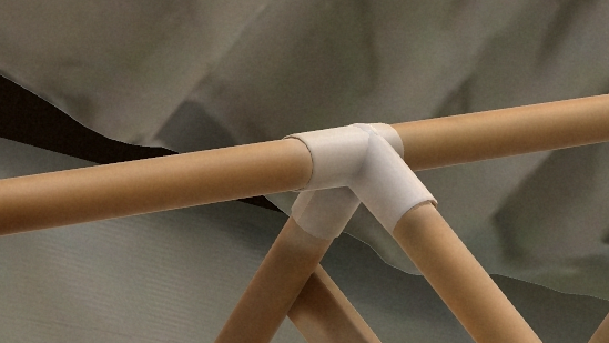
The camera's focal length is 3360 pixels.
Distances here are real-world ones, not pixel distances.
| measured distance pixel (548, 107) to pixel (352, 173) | 0.11 m. |
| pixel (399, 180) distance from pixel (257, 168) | 0.06 m. |
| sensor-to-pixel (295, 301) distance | 1.19 m. |
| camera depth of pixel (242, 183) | 1.11 m. |
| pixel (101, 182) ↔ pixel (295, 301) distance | 0.15 m. |
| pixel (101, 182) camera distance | 1.07 m. |
